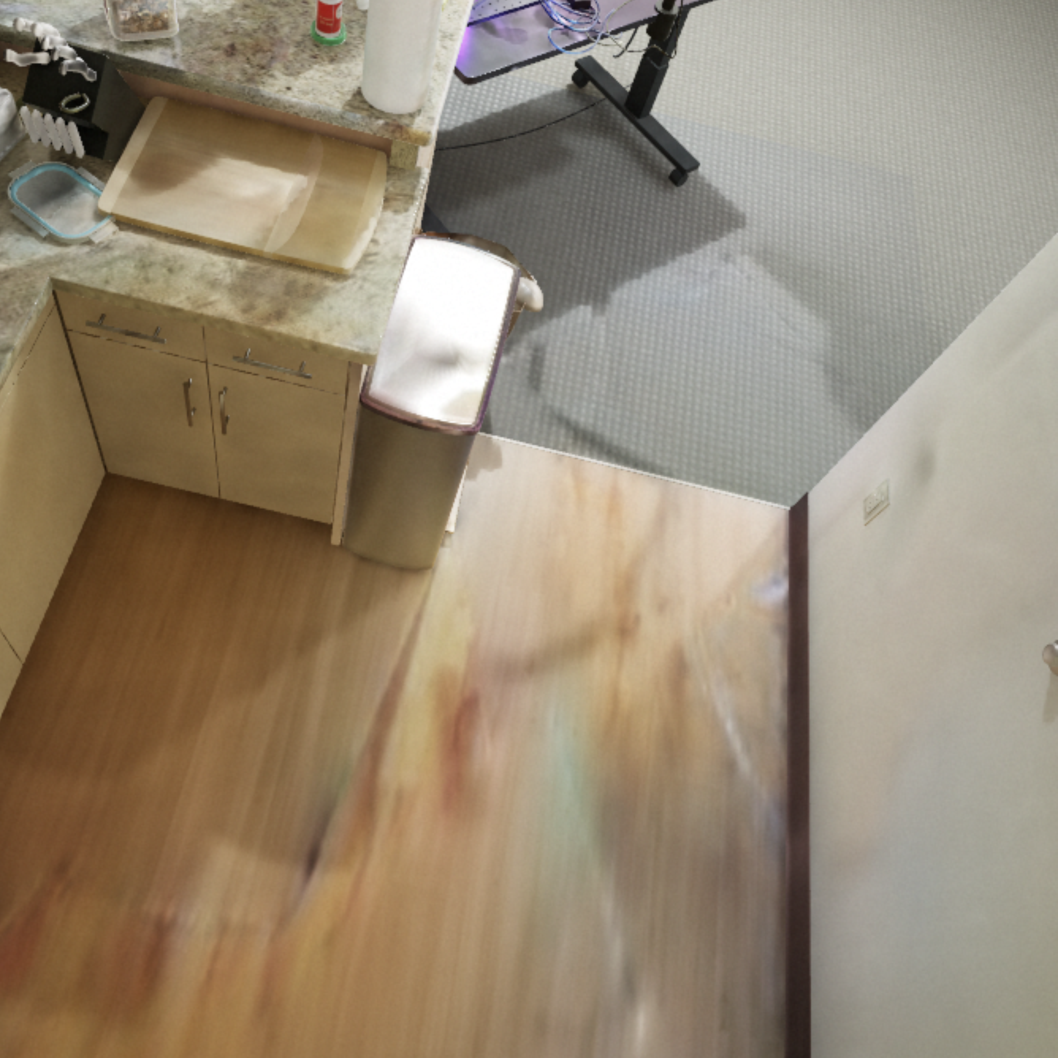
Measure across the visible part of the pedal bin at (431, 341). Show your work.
Physical size ≈ 79.9 cm
Edges: (380, 561), (466, 243)
Apparent size = √((466 - 380)² + (561 - 243)²) = 329 px
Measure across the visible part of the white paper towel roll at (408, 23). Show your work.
Physical size ≈ 12.8 cm
Edges: (367, 17), (438, 28)
Apparent size = √((438 - 367)² + (28 - 17)²) = 72 px
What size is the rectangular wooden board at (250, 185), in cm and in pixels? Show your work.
Physical size ≈ 49.6 cm
Edges: (122, 154), (378, 217)
Apparent size = √((378 - 122)² + (217 - 154)²) = 264 px
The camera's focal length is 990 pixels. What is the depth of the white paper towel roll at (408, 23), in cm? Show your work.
Depth = focal length · physical size / apparent size = 990 · 12.8 / 72 = 176.0 cm
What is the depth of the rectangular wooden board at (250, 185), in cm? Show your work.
Depth = focal length · physical size / apparent size = 990 · 49.6 / 264 = 186.0 cm
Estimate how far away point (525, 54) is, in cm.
241.8
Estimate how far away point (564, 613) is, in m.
2.50
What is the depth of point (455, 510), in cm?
256.3
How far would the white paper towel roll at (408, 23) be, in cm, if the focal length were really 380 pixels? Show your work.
Depth = focal length · physical size / apparent size = 380 · 12.8 / 72 = 67.6 cm
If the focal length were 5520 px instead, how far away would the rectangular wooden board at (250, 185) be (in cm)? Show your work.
Depth = focal length · physical size / apparent size = 5520 · 49.6 / 264 = 1037.1 cm
